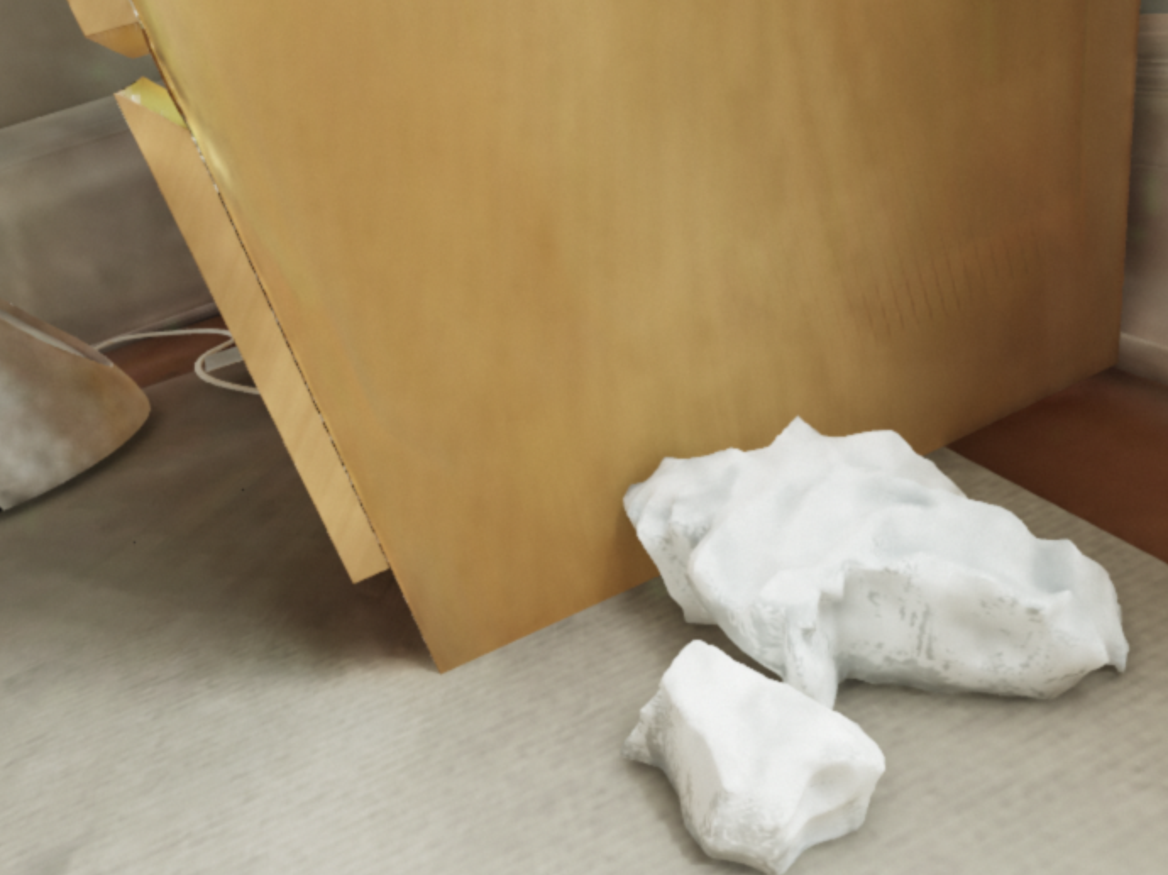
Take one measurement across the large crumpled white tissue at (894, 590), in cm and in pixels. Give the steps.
Actual size ≈ 18.7 cm
Edges: (681, 458), (1059, 694)
Apparent size = √((1059 − 681)² + (694 − 458)²) = 446 px
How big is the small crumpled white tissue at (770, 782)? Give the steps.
Actual size ≈ 9.2 cm
Edges: (640, 709), (855, 830)
Apparent size = √((855 − 640)² + (830 − 709)²) = 247 px
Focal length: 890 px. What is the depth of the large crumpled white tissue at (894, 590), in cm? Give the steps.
Distance from the camera = focal length × actual size ÷ apparent size = 890 × 18.7 ÷ 446 = 37.3 cm
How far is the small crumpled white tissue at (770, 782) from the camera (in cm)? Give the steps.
Distance from the camera = focal length × actual size ÷ apparent size = 890 × 9.2 ÷ 247 = 33.1 cm
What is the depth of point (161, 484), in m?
0.737
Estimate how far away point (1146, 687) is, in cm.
35.8
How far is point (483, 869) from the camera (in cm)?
35.5
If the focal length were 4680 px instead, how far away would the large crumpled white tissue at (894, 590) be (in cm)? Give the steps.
Distance from the camera = focal length × actual size ÷ apparent size = 4680 × 18.7 ÷ 446 = 196.2 cm
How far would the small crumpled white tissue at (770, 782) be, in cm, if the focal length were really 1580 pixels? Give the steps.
Distance from the camera = focal length × actual size ÷ apparent size = 1580 × 9.2 ÷ 247 = 58.9 cm
